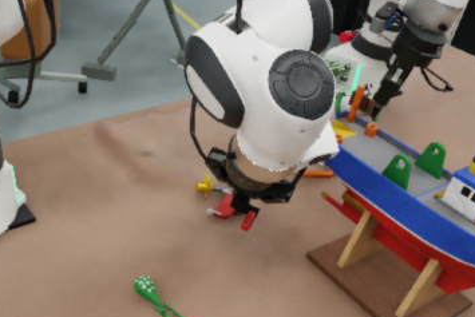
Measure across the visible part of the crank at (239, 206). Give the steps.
True size ~ 4.7 cm
Opposite edges: (232, 199), (253, 221)
Apparent size = sqrt((253 - 232)**2 + (221 - 199)**2) = 30 px
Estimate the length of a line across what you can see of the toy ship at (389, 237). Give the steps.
True size ~ 24.7 cm
Opposite edges: (342, 290), (449, 171)
Apparent size = sqrt((449 - 342)**2 + (290 - 171)**2) = 160 px
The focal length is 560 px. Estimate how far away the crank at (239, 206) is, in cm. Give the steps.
Depth = focal length * true size / apparent size = 560 * 4.7 / 30 = 87.7 cm
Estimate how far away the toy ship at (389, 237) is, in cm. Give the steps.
Depth = focal length * true size / apparent size = 560 * 24.7 / 160 = 86.5 cm
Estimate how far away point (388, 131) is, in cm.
138.0
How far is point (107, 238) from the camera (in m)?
0.95
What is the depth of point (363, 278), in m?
0.92
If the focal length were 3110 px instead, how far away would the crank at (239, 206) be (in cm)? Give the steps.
Depth = focal length * true size / apparent size = 3110 * 4.7 / 30 = 487.2 cm
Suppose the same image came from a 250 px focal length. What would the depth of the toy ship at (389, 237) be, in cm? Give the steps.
Depth = focal length * true size / apparent size = 250 * 24.7 / 160 = 38.6 cm
